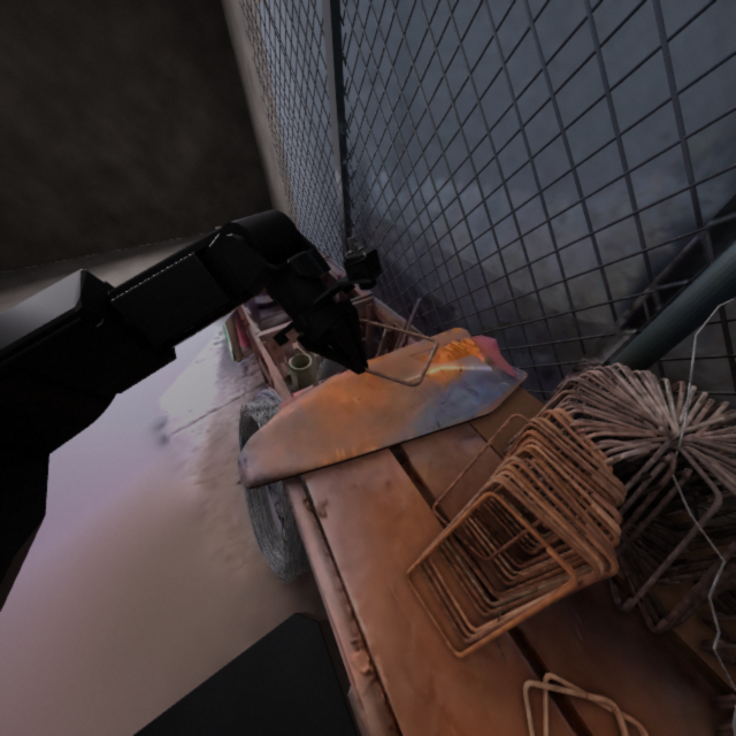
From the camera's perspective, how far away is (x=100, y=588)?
3.728ft

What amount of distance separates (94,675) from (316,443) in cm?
145.8

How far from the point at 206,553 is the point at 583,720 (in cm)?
145.8

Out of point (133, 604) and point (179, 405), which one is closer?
point (133, 604)

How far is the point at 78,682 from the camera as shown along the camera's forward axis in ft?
3.129

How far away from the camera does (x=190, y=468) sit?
1496 millimetres

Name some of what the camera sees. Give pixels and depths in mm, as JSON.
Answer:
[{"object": "long flat board", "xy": [465, 388], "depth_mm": 578}]

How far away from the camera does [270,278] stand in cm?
26.2

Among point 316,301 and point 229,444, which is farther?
point 229,444

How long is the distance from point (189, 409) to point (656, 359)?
7.247ft

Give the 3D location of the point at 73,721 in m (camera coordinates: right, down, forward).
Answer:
(-1.028, 1.232, 0.894)

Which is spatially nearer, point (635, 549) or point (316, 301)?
point (316, 301)

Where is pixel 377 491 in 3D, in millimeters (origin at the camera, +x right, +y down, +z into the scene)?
(17, 215, 446)

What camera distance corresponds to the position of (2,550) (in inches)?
8.46

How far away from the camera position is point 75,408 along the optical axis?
0.284 meters

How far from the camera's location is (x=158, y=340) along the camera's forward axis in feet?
0.942

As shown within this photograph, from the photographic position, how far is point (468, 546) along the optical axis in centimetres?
38.5

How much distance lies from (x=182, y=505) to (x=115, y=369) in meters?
1.487
